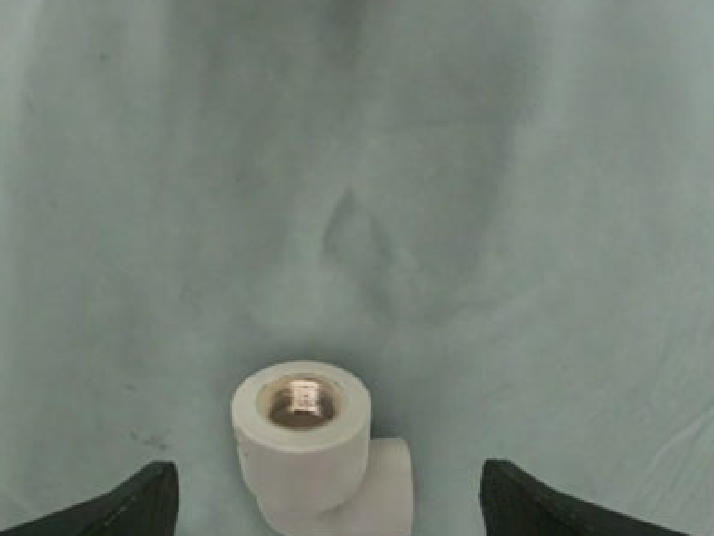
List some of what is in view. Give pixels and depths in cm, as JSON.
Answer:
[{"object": "white pipe fitting", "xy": [350, 486], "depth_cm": 12.0}]

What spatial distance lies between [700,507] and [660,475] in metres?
0.055

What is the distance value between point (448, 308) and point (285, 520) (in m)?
0.077

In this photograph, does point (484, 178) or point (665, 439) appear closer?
point (484, 178)

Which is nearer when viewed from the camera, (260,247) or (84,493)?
(260,247)

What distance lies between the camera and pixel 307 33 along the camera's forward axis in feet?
0.383

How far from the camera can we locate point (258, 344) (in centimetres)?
14.0

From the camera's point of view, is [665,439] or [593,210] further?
[665,439]

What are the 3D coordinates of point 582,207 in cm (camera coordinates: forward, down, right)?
(13.7, -1.8, 6.8)

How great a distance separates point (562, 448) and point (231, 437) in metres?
0.119

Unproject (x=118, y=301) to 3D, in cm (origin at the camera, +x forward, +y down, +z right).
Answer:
(13.3, 1.0, -7.0)

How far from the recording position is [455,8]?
11.8cm

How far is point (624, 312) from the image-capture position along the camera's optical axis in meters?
0.149

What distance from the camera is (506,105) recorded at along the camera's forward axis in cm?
12.6

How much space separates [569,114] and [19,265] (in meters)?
0.171

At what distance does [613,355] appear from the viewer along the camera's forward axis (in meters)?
0.153

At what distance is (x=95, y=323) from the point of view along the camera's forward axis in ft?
0.439

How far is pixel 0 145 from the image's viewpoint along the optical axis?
0.378 ft
